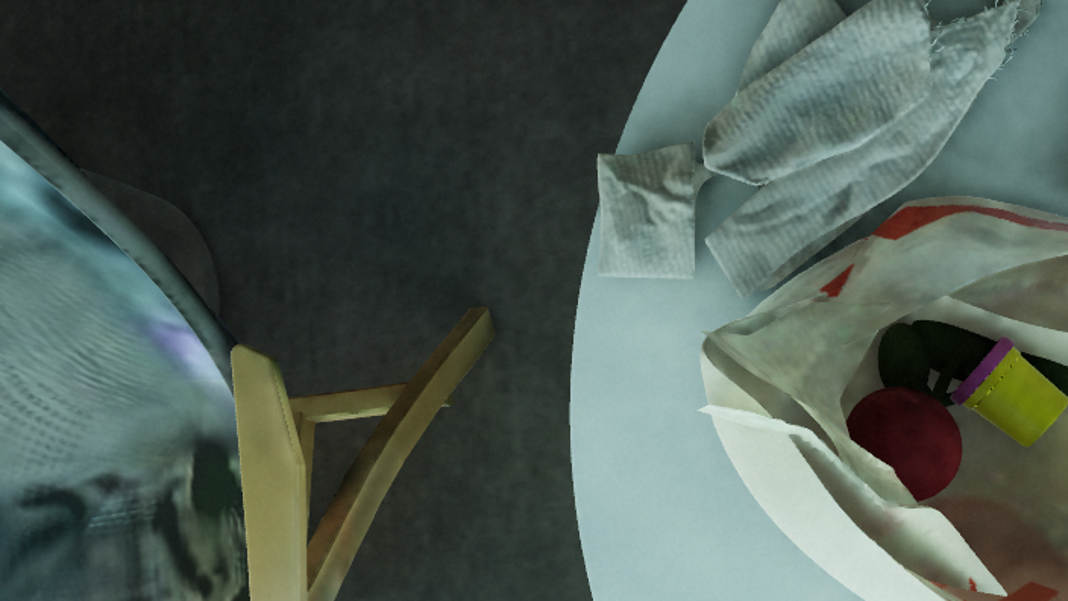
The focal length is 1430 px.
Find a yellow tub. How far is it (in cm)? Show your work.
Location: (1023, 395)
Edge pixels: (977, 366), (1048, 428)
Apparent span = √((1048 - 977)² + (428 - 366)²) = 94 px
True span ≈ 5.6 cm
Depth = focal length × true span / apparent span = 1430 × 5.6 / 94 = 85.2 cm
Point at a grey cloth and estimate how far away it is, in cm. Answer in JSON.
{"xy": [879, 119], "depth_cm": 87.5}
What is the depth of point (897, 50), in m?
0.880
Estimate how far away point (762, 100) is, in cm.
90.7
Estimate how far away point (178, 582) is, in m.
1.486
